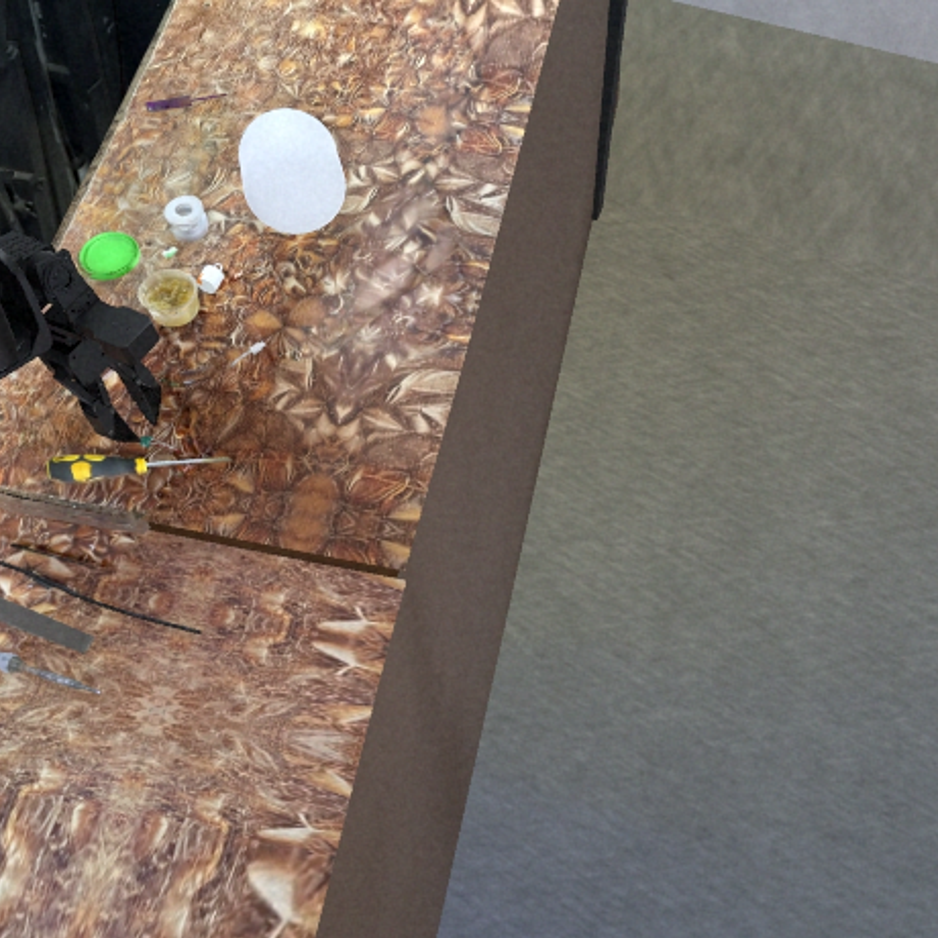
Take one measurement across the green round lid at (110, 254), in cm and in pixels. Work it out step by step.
Real span ≈ 8.0 cm
Endpoints: (77, 254), (140, 254)
Span in the image = 140 - 77 = 63 px
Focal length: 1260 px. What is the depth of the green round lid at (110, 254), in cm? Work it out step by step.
Distance from the camera = focal length * real span / span in the image = 1260 * 8.0 / 63 = 160.0 cm
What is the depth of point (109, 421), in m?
1.437
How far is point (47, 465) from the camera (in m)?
1.469
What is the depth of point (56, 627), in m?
1.423
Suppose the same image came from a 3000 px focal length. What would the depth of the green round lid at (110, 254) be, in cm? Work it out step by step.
Distance from the camera = focal length * real span / span in the image = 3000 * 8.0 / 63 = 381.0 cm
